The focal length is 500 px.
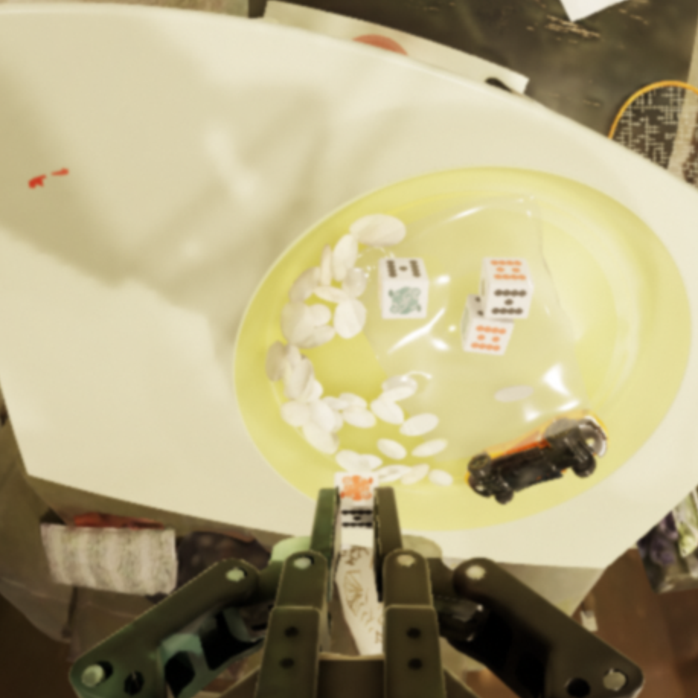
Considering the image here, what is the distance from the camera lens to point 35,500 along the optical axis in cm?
154.5

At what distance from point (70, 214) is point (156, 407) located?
101 millimetres

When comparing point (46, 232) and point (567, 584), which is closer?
point (46, 232)

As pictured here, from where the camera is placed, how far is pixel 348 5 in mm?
701

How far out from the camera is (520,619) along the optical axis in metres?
0.102

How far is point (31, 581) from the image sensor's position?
1505 millimetres

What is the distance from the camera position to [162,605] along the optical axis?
0.357ft

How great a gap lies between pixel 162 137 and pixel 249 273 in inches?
2.35

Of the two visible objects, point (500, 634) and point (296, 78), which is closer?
point (500, 634)

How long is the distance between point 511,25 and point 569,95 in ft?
0.541

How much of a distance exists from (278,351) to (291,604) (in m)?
0.106

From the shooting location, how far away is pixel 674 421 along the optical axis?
22.8cm

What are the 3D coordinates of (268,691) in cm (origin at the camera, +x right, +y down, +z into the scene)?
(-1.6, 6.6, 8.2)

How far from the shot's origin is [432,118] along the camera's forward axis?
0.485 feet

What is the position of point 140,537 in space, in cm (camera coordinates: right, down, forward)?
(-72.8, 63.7, 156.1)

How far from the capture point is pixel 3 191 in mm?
159
